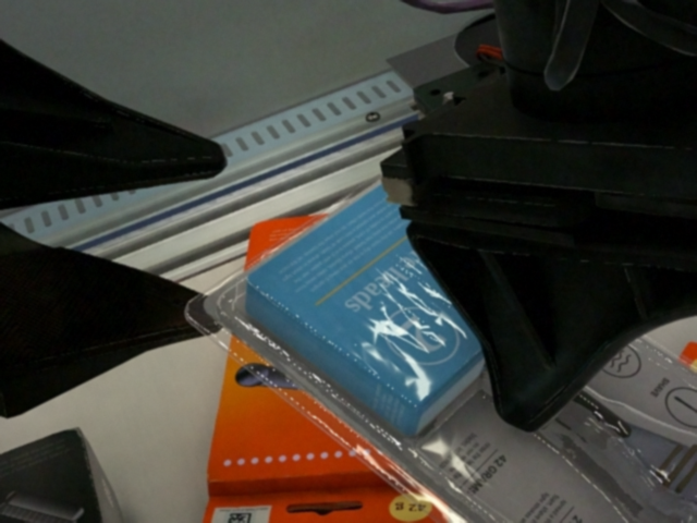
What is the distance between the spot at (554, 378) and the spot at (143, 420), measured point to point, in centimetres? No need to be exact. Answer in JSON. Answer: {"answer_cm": 27}
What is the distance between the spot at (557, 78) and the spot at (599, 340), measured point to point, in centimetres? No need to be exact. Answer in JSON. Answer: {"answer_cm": 11}
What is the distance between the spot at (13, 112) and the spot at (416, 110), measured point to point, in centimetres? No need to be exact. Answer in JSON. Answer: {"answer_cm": 41}
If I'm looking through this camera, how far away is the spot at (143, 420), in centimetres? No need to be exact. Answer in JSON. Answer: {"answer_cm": 50}
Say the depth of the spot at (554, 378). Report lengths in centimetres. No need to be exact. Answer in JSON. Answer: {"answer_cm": 28}
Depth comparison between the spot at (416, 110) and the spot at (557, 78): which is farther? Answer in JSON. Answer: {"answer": "spot at (416, 110)"}
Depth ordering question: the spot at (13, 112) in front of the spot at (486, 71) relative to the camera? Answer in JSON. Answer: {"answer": true}
